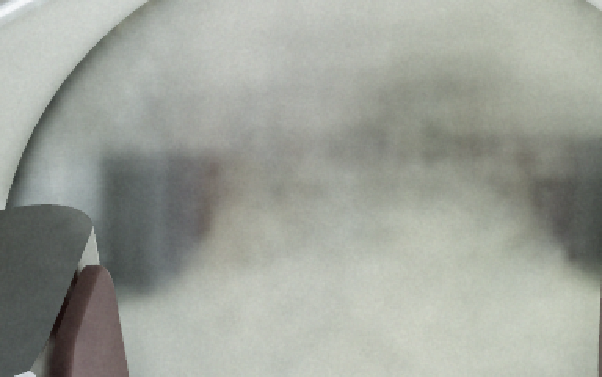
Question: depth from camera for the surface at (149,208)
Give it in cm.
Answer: around 20.1 centimeters

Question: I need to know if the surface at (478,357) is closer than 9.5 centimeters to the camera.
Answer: no

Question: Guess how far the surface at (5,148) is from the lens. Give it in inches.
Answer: around 7.4 inches

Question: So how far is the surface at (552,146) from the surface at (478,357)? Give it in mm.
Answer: around 42 millimeters

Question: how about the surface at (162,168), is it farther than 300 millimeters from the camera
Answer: no

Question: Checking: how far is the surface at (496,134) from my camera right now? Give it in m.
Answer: around 0.191 meters

